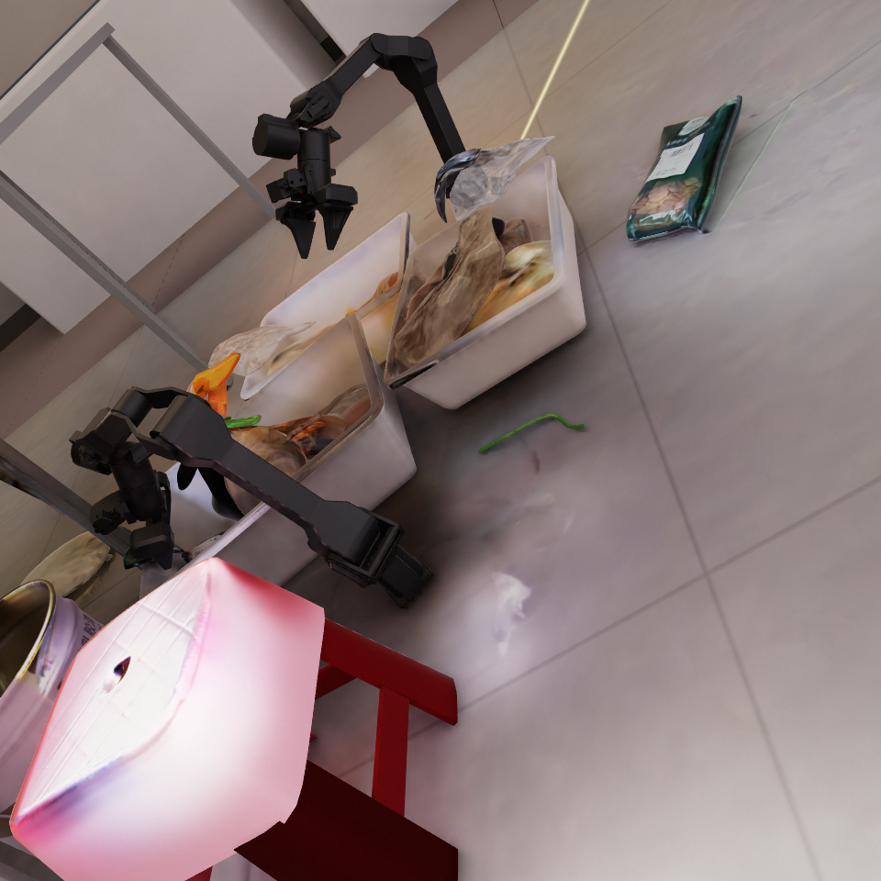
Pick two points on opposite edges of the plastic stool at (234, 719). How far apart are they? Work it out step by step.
Actual size ≈ 42.8 cm
Edges: (47, 719), (457, 719)
Size in pixels = 457 - 47 = 410 px
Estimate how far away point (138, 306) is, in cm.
223.9
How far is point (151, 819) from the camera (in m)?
0.861
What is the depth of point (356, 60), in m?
1.709
